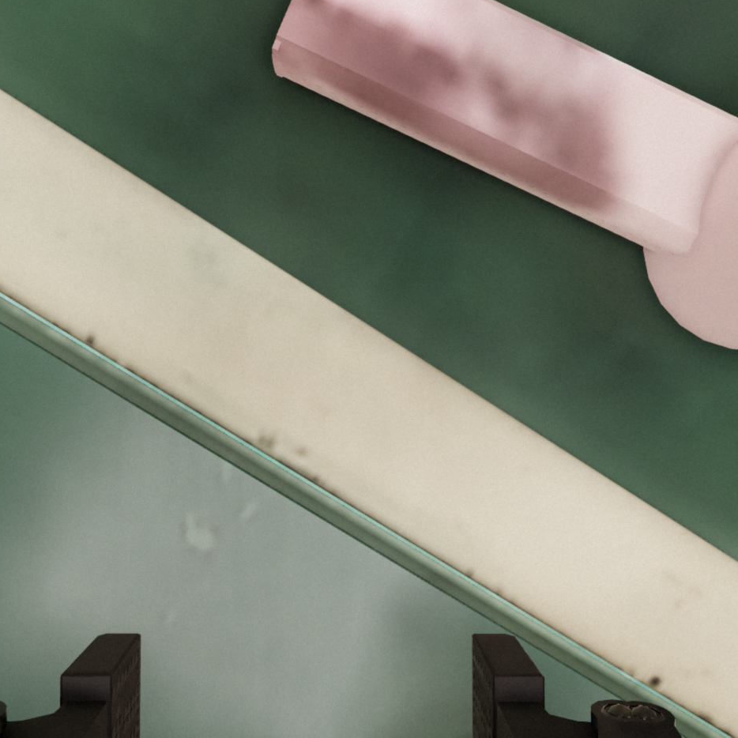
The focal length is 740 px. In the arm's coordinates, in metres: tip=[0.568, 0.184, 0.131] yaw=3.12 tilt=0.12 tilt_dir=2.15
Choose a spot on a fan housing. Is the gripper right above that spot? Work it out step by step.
Fan housing: at (364, 32)
Where the gripper would land: (297, 542)
Offset right in the image ~ 0.015 m
Offset up in the image ~ 0.126 m
Image right, in the arm's axes = (cos(yaw), sin(yaw)) = (cos(3.12), sin(3.12)) = (-1.000, 0.022)
Image up, in the arm's axes = (-sin(yaw), cos(yaw)) = (-0.022, -1.000)
Move = offset right * image right + offset up * image up = 0.015 * (-1.000, 0.022) + 0.126 * (-0.022, -1.000) = (-0.018, -0.126) m
Target = tip + move = (0.568, 0.184) + (-0.018, -0.126) = (0.550, 0.058) m
Distance to move = sqrt((-0.018)**2 + (-0.126)**2) = 0.127 m
Lined up (within 0.02 m)? 0.127 >= 0.02, so no
